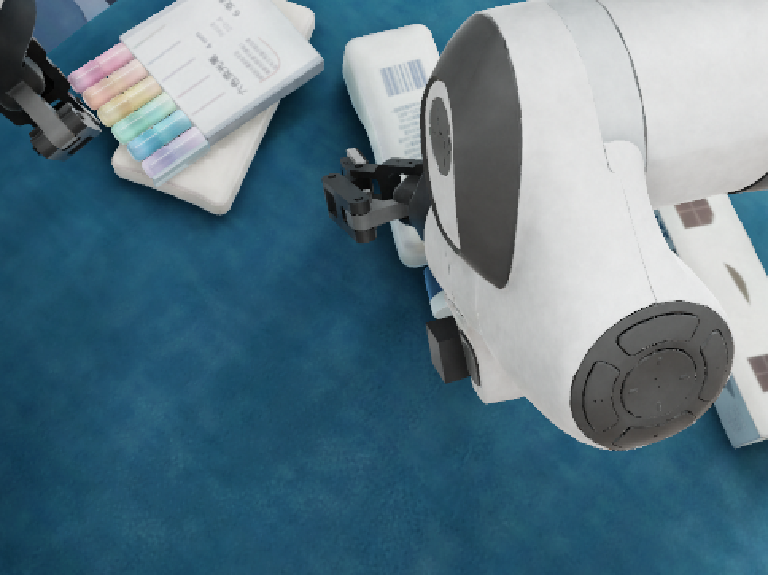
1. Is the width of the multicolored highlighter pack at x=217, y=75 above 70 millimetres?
Yep
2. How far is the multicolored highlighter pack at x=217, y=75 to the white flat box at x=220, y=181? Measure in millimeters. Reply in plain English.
Estimated: 70 millimetres.
